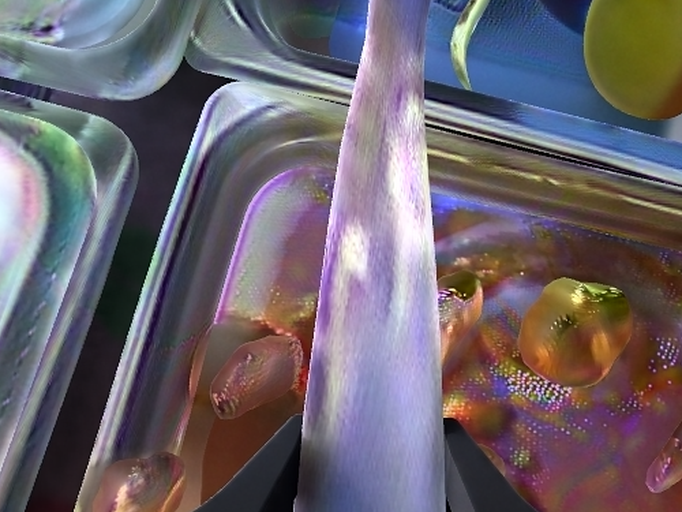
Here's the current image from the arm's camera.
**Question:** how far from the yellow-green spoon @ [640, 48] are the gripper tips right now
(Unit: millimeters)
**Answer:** 257 millimeters

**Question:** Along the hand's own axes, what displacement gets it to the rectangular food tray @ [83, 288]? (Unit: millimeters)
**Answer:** Left by 102 millimeters, down by 11 millimeters, forward by 87 millimeters

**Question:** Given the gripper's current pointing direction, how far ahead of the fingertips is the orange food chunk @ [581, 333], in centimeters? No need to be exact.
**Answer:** 9 centimeters

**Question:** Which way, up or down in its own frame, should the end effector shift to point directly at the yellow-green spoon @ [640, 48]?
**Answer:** Up

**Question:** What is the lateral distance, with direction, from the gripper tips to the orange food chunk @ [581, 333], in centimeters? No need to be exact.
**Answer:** Right by 7 centimeters

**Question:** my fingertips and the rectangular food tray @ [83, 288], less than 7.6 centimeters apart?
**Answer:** No

